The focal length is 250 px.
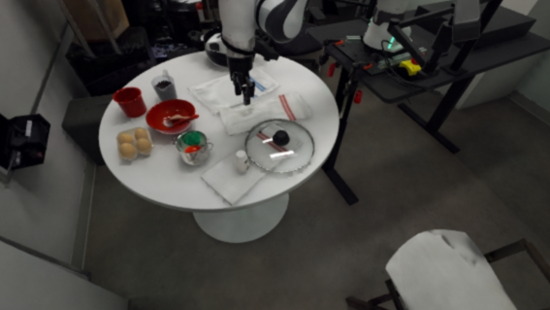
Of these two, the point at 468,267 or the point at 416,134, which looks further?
the point at 416,134

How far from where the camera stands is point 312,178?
163.7 centimetres

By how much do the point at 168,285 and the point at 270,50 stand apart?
3.864ft

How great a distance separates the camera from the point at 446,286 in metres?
0.887

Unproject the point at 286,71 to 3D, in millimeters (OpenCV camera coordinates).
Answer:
(62, -408, 1180)

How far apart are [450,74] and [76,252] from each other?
1.871m

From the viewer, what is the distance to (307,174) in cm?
81.6

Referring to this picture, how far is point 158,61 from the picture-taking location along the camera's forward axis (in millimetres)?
1843

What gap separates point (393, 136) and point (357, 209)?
733 millimetres

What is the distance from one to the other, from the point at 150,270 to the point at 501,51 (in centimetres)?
200.7

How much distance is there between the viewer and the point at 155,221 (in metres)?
1.467

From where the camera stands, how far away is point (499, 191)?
1.575 m

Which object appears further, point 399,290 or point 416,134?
point 416,134

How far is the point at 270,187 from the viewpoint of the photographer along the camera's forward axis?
78.7cm

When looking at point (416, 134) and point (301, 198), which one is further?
point (416, 134)

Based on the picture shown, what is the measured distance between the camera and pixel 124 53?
149.3 cm

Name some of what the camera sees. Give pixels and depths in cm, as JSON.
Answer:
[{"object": "red bowl", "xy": [175, 109], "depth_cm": 96.6}, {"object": "white chair", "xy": [471, 308], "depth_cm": 86.5}, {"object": "white towel", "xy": [287, 109], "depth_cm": 100.2}, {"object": "glass lid", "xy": [294, 146], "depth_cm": 84.6}]

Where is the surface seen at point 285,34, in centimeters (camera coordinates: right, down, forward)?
(2.9, -30.2, 60.1)
